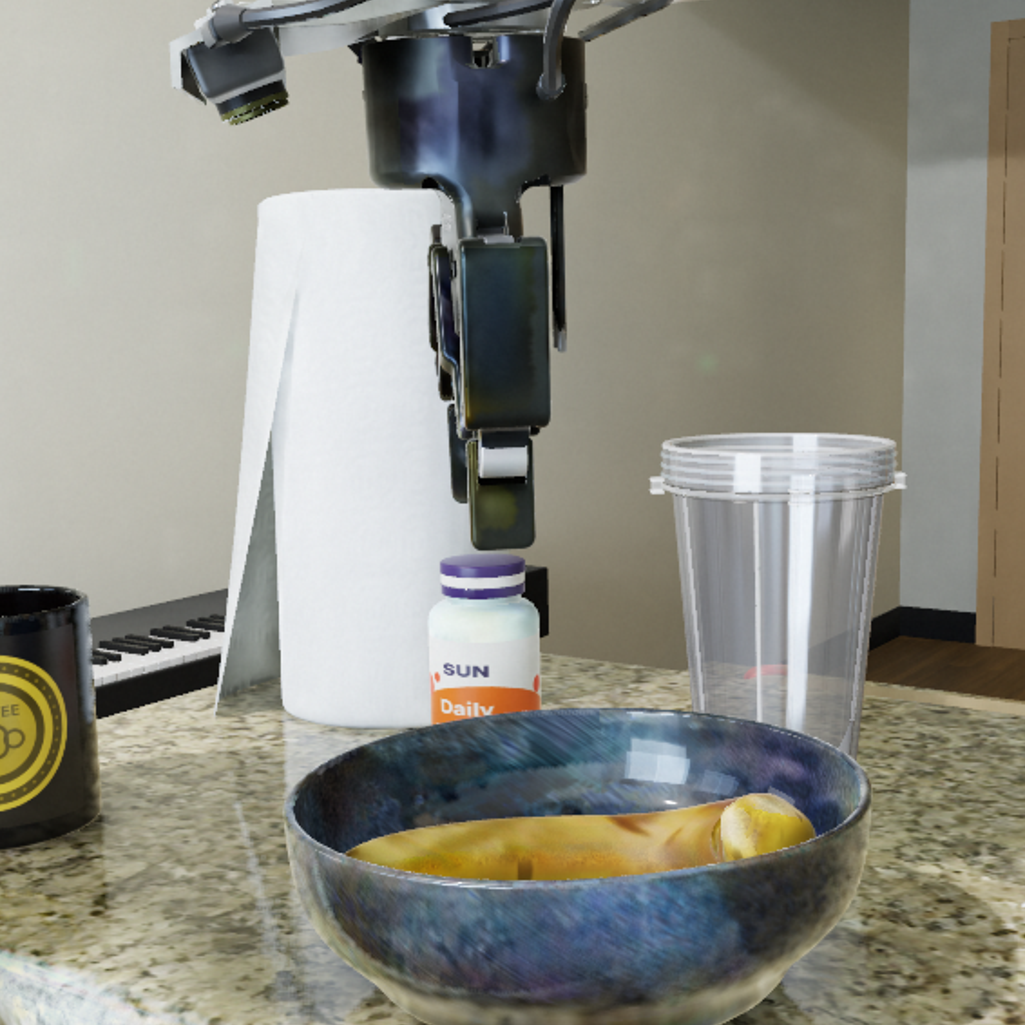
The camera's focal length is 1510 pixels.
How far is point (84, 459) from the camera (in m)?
2.392
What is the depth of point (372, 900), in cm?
42.1
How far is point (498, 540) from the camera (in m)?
0.507
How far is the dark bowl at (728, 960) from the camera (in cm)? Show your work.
True size ≈ 16.6 cm
Edges: (293, 880), (860, 880)
Size in pixels = 860 − 293 = 567 px
Depth = focal length × true size ÷ size in pixels = 1510 × 16.6 ÷ 567 = 44.2 cm
